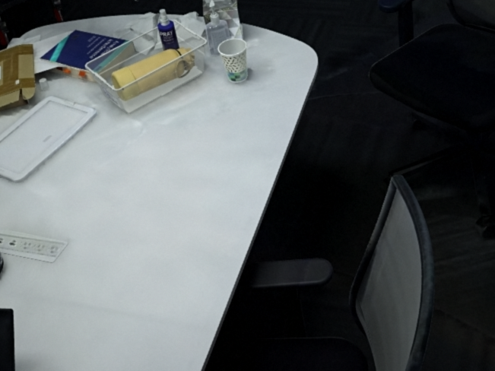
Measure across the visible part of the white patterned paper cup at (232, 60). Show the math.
Actual size ≈ 13.1 cm
Edges: (232, 38), (233, 82)
Size in pixels = √((233 - 232)² + (82 - 38)²) = 44 px
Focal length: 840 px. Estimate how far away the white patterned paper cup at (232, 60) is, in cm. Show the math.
Distance = focal length × actual size / size in pixels = 840 × 13.1 / 44 = 250.1 cm
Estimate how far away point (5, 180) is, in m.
2.323
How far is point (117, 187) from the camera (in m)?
2.253
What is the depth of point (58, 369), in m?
1.812
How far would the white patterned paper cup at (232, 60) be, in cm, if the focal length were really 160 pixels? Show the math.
Distance = focal length × actual size / size in pixels = 160 × 13.1 / 44 = 47.6 cm
